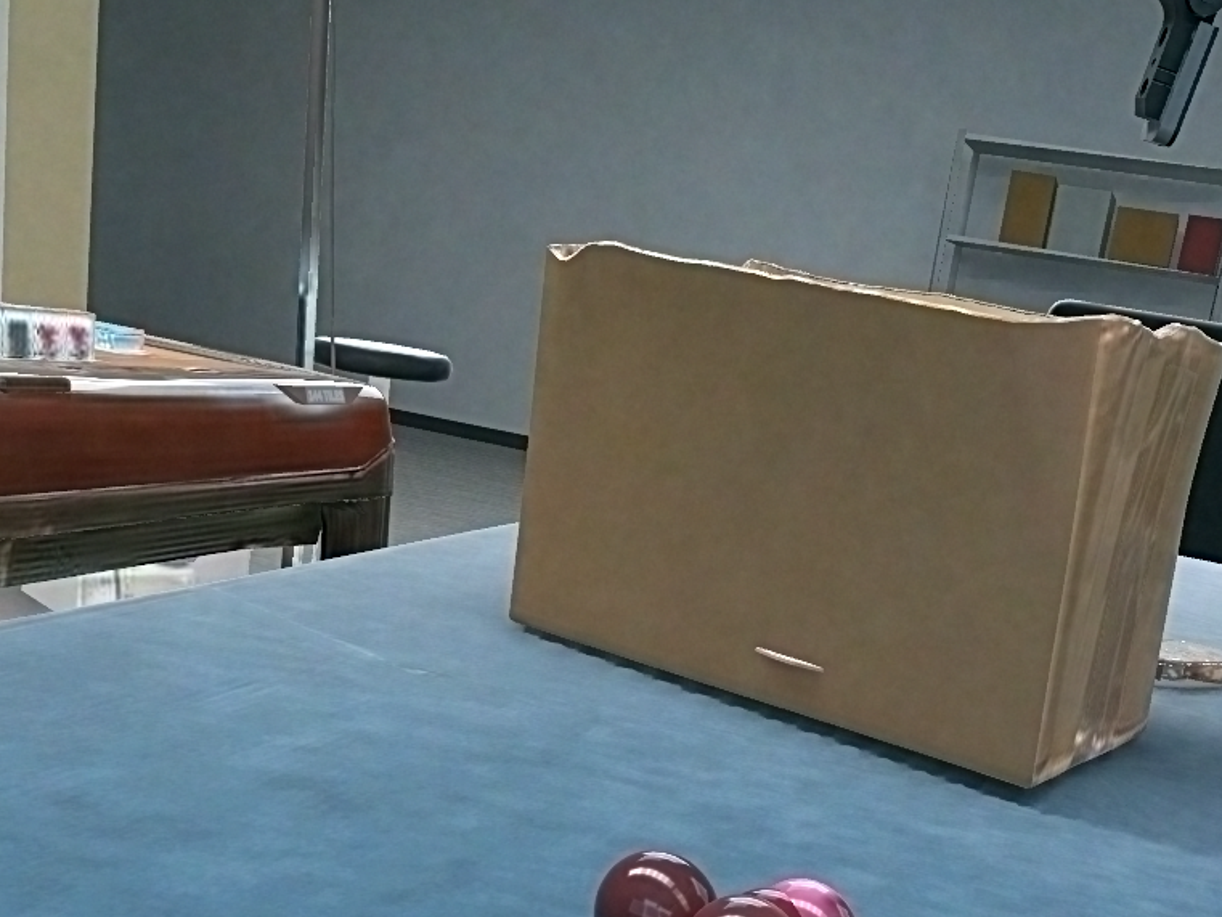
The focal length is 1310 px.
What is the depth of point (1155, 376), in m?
0.423
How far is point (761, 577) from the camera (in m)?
0.470
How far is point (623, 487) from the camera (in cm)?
49.7
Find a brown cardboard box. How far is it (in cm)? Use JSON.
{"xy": [879, 530], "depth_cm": 44.0}
